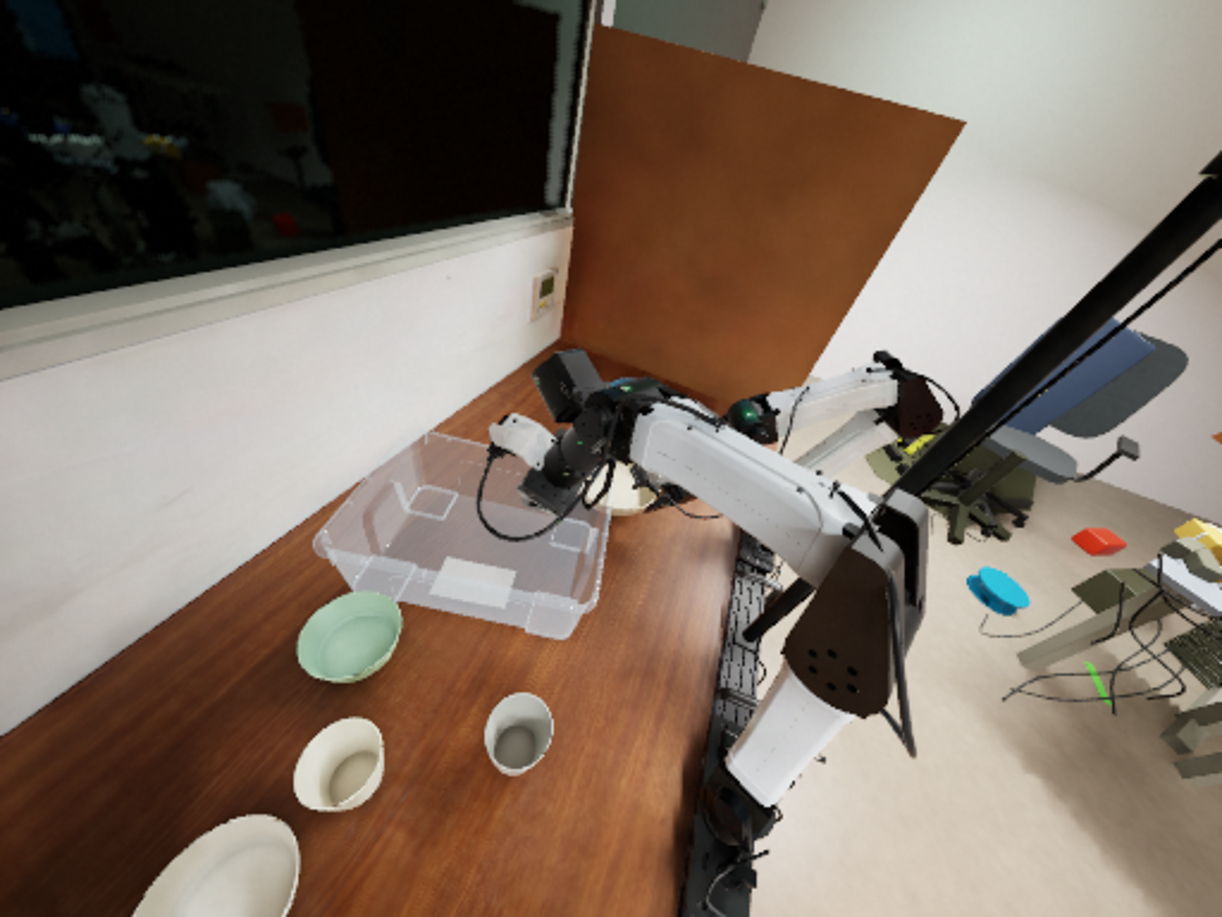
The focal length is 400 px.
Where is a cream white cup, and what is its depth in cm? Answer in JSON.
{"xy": [342, 767], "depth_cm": 46.5}
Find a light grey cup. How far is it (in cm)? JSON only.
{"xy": [511, 753], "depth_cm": 50.9}
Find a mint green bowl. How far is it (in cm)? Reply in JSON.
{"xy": [361, 650], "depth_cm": 55.7}
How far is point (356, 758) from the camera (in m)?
0.47
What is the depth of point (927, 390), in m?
0.58
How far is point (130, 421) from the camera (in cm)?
42.1
